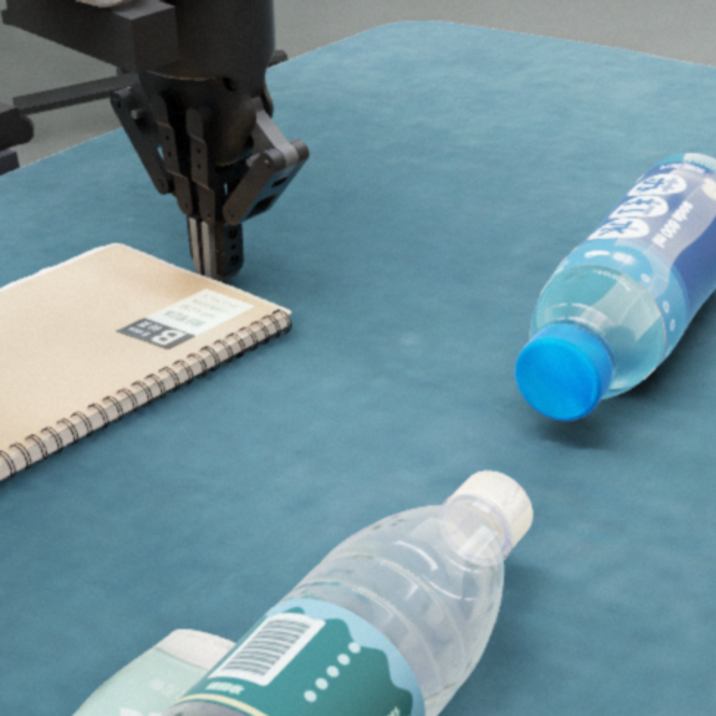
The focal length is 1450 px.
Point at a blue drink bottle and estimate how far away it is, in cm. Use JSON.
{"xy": [685, 257], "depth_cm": 70.1}
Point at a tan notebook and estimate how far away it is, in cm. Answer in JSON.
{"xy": [118, 332], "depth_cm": 73.7}
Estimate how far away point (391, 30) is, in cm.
122.4
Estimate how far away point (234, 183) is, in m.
0.78
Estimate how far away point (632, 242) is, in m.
0.68
